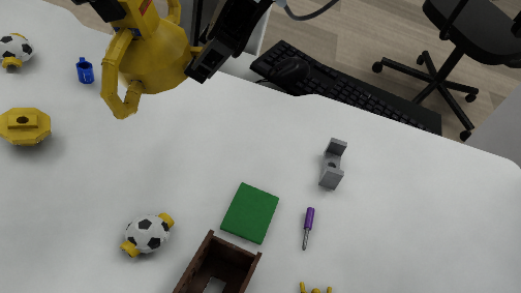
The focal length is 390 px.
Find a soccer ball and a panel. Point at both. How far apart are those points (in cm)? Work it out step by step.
Soccer ball: at (140, 235), depth: about 39.3 cm
Panel: at (255, 214), depth: about 47.1 cm
Difference across the image: about 10.7 cm
Depth difference = 47.1 - 39.3 = 7.8 cm
Distance = sqrt(difference across the image^2 + depth difference^2) = sqrt(10.7^2 + 7.8^2) = 13.2 cm
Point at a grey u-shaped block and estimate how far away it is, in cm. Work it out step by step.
Position in the image: (329, 157)
Edges: (329, 188), (337, 138)
Span in the image = sqrt((337 - 329)^2 + (188 - 138)^2) = 51 px
Physical span: about 7.2 cm
Distance from the camera = focal length * physical span / span in the image = 390 * 7.2 / 51 = 55.1 cm
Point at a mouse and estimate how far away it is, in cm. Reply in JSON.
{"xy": [293, 68], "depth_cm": 75.1}
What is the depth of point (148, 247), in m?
0.396
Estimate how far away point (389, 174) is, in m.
0.595
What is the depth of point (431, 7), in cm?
169.7
